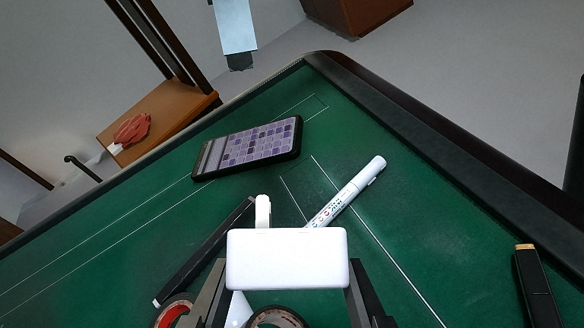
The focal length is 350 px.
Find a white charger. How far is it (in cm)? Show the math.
Position in the image: (319, 256)
Edge pixels: (226, 243), (346, 241)
Apparent span = √((346 - 226)² + (243 - 241)²) = 120 px
Physical span ≈ 4.8 cm
Distance from the camera = focal length × physical span / apparent span = 350 × 4.8 / 120 = 14.0 cm
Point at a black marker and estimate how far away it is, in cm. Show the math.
Position in the image: (189, 266)
Edge pixels: (183, 278), (232, 223)
Apparent span = √((232 - 183)² + (278 - 223)²) = 74 px
Physical span ≈ 7.4 cm
Distance from the camera = focal length × physical span / apparent span = 350 × 7.4 / 74 = 35.0 cm
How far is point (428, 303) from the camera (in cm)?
26.1
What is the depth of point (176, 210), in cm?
46.3
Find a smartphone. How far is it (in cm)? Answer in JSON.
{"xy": [267, 142], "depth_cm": 45.8}
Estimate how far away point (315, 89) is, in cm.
51.7
